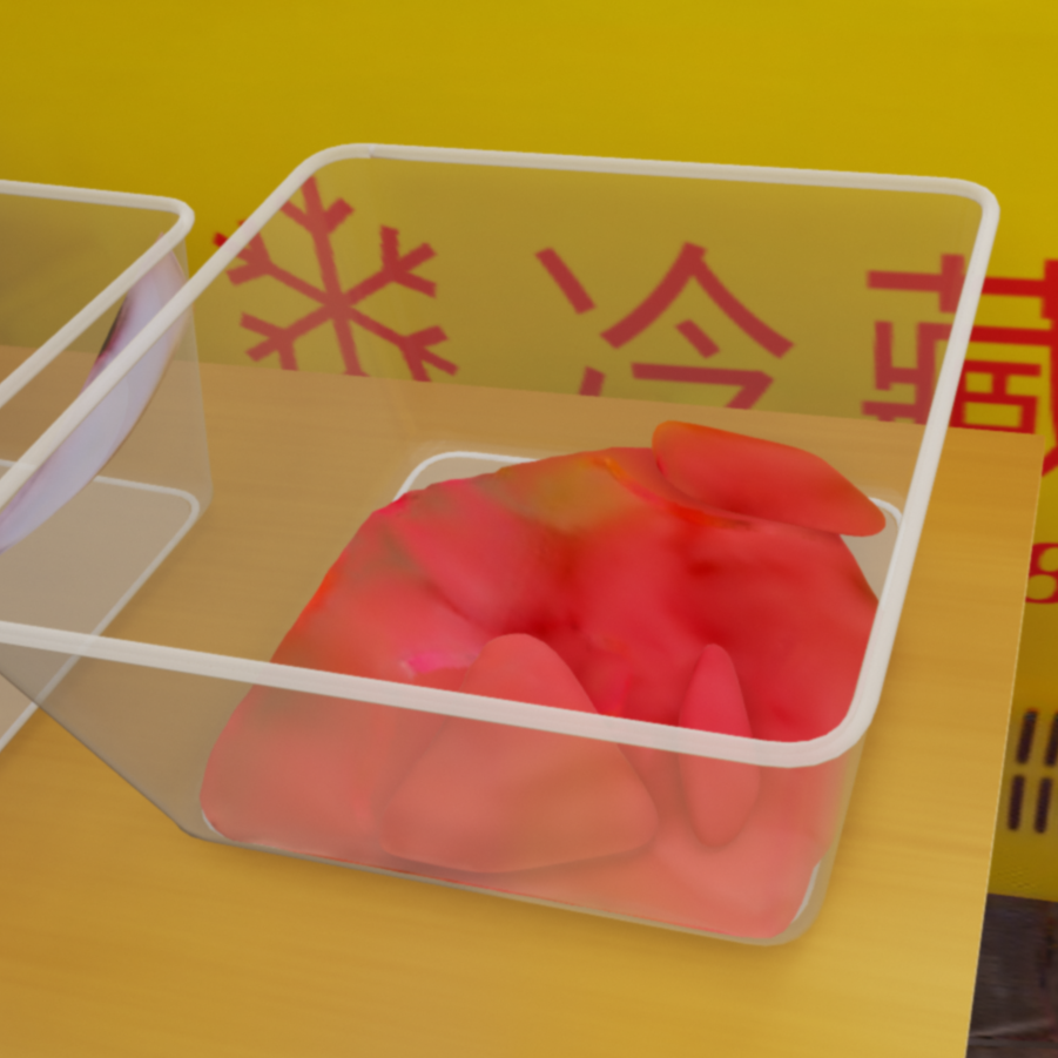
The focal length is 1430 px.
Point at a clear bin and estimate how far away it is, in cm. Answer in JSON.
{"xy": [323, 405], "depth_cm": 62.0}
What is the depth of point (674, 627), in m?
0.569
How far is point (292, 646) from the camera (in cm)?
57.9
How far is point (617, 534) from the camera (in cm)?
61.2
